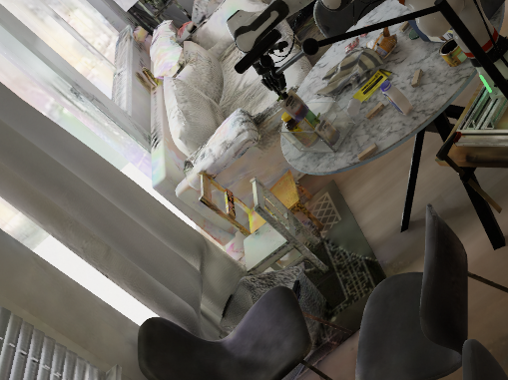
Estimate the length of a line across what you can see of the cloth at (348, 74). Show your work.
Real size ≈ 28.4 cm
Edge pixels: (325, 96), (375, 51)
Size in the image = √((375 - 325)² + (96 - 51)²) = 67 px
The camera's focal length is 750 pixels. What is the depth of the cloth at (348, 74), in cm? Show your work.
Depth = focal length · real size / size in the image = 750 · 28.4 / 67 = 317.9 cm
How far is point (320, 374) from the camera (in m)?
2.711
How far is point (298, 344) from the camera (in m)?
2.711
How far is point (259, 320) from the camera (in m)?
2.981
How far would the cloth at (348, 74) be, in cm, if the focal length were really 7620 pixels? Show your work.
Depth = focal length · real size / size in the image = 7620 · 28.4 / 67 = 3230.0 cm
